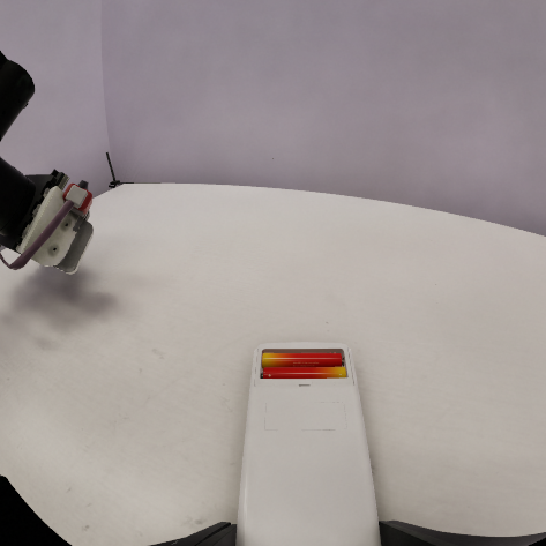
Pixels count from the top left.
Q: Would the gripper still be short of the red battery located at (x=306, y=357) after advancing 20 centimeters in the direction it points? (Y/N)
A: N
